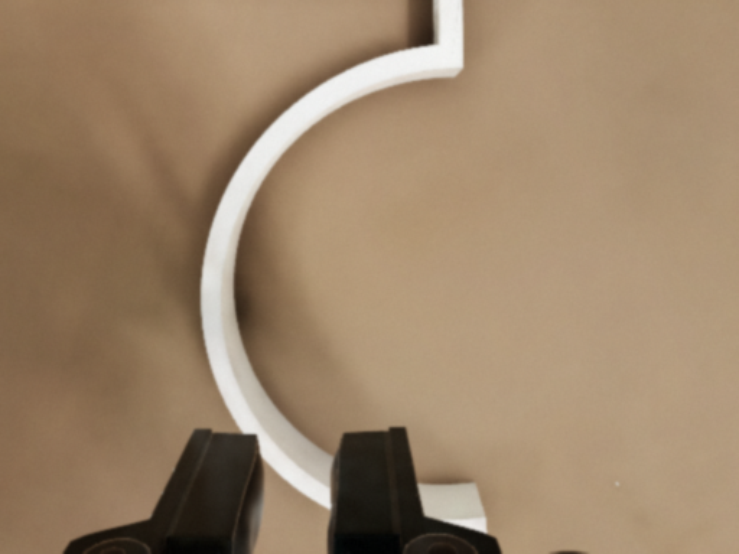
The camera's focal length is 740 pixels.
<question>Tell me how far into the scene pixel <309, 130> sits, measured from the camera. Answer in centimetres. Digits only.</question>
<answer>25.3</answer>
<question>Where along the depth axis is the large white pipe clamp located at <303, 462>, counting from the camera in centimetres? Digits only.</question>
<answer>25.6</answer>
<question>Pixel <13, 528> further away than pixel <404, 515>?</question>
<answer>Yes.</answer>
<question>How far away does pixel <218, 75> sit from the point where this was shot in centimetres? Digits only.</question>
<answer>24.9</answer>
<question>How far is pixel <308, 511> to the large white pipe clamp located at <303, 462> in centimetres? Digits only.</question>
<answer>3.6</answer>
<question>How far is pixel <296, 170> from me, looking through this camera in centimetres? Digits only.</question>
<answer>25.6</answer>
